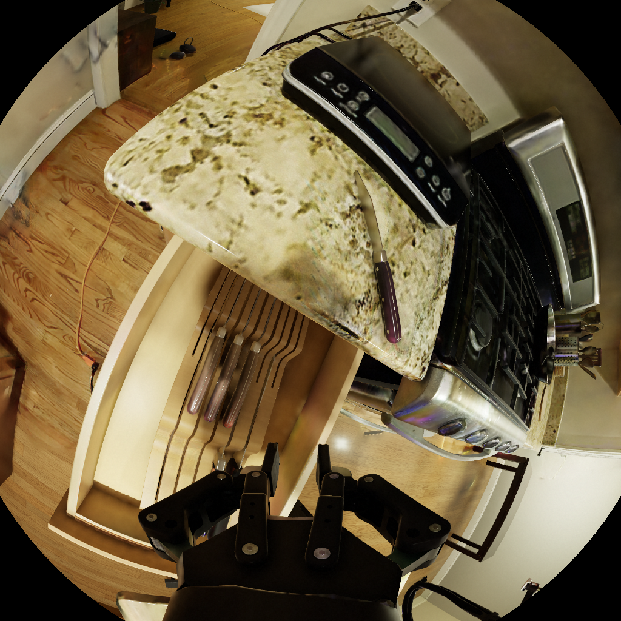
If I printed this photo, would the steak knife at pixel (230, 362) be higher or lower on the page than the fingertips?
higher
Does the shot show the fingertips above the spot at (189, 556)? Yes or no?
yes
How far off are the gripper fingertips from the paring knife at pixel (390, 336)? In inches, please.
5.8 in
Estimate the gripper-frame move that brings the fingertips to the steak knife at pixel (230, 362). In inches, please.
3.3 in left, then 1.9 in up, then 4.6 in forward
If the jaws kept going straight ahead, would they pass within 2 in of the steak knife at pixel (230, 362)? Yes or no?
no
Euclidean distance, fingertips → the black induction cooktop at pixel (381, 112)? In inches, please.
13.9 in
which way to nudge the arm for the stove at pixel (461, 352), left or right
right
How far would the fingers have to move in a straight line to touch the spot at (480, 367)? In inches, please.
17.0 in
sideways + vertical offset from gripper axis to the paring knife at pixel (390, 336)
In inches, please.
3.6 in right, then 3.2 in up
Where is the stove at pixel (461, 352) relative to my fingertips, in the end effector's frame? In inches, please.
8.4 in right, then 2.0 in up, then 5.2 in forward
